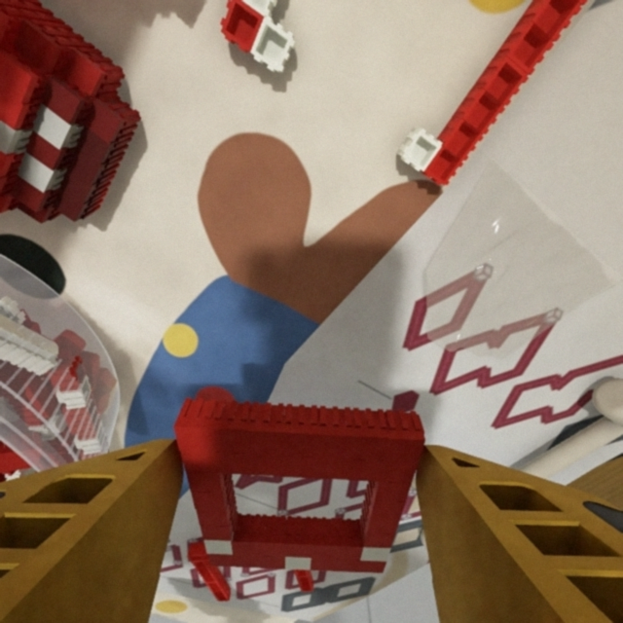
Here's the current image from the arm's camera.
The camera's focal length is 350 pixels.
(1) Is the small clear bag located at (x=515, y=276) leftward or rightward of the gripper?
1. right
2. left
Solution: 1
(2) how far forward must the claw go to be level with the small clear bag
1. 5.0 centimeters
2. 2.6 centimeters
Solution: 1
